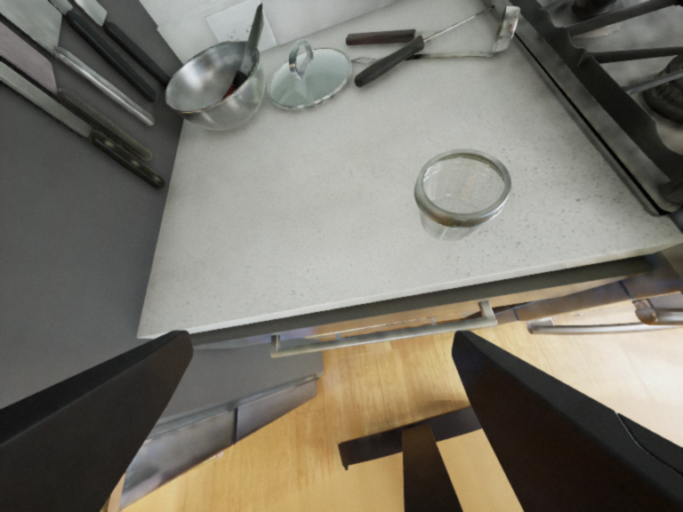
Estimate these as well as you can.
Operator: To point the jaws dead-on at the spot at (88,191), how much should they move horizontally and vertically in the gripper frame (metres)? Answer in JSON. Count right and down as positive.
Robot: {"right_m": -0.338, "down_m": -0.035}
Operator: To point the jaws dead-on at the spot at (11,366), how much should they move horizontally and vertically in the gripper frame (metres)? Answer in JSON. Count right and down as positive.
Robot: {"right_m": -0.313, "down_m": 0.120}
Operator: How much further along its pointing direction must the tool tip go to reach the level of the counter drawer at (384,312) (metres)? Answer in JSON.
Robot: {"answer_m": 0.208}
